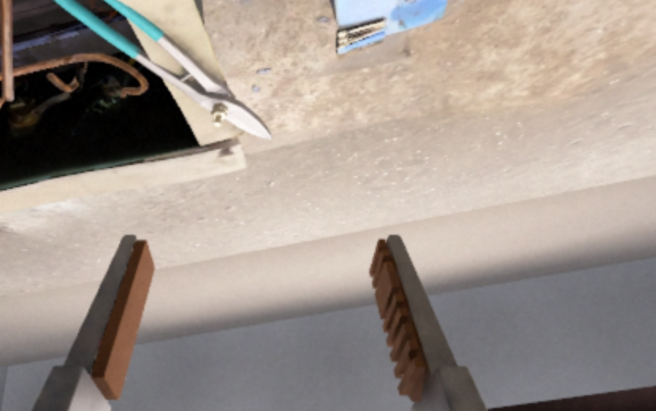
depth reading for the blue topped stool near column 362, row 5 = 83.9 centimeters
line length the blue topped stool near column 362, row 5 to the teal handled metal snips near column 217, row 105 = 66.8 centimeters
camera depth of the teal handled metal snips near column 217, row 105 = 30.7 centimeters
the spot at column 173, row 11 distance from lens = 23.6 centimeters
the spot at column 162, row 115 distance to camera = 40.3 centimeters
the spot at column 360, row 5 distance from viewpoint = 83.8 centimeters
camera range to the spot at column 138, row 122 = 40.1 centimeters
